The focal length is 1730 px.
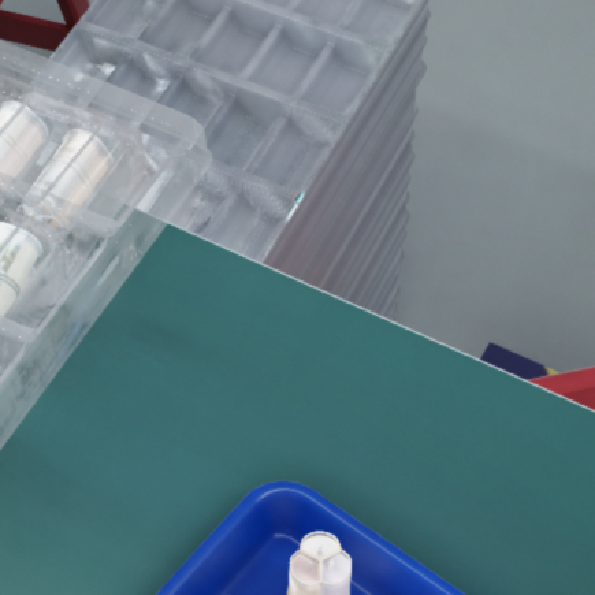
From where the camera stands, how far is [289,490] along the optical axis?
1034 mm

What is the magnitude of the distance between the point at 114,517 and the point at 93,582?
44 millimetres

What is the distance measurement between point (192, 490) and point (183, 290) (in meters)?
0.153

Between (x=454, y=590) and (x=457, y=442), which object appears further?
(x=457, y=442)

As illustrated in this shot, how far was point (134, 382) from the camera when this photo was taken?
111.6cm

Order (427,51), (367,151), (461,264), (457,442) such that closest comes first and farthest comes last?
(457,442) < (367,151) < (461,264) < (427,51)

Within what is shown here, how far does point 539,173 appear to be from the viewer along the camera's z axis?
2.198 meters

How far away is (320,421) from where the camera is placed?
43.37 inches

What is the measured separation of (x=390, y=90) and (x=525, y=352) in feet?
1.819

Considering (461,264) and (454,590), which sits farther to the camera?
(461,264)

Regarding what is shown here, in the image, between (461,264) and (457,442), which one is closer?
(457,442)

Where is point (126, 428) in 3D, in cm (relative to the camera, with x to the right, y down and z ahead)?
(-10.8, 8.3, 109.5)

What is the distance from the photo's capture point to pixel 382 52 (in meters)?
1.521

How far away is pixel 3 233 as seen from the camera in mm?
1094

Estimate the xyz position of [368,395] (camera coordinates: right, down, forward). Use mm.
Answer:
(46, 63, 1114)

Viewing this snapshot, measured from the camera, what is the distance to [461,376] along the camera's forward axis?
1124mm

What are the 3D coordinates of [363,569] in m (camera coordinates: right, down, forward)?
(0.039, 0.160, 1.025)

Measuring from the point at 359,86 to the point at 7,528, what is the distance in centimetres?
62.8

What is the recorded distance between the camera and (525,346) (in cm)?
203.9

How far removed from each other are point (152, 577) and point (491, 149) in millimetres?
1281

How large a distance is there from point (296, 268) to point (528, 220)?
0.720m

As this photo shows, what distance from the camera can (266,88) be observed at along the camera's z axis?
1.490 m

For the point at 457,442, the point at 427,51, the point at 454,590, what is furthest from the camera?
the point at 427,51
